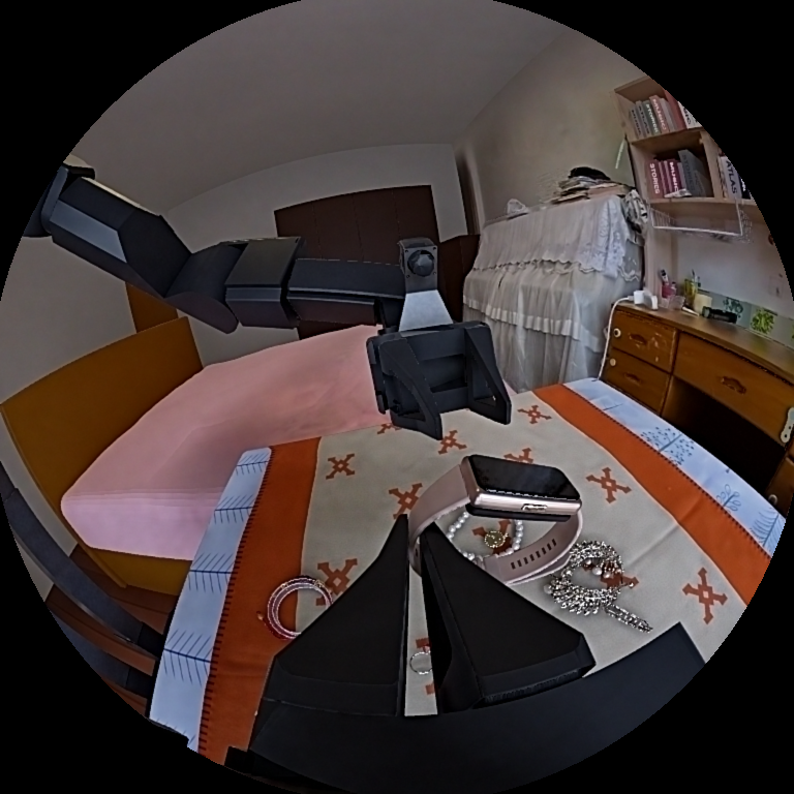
Exercise: find the lateral displacement from the fingertips to the clear bangle seen at 272,616. Report lengths in mm. -> Around 111 millimeters to the left.
Please tell me how far I should go up or down in the tool frame to center on the clear bangle seen at 272,616. Report lengths in mm. -> Jog 151 millimeters down.
What's the approach distance from the fingertips to the clear bangle seen at 272,616? Report lengths in mm. -> Approximately 26 millimeters.
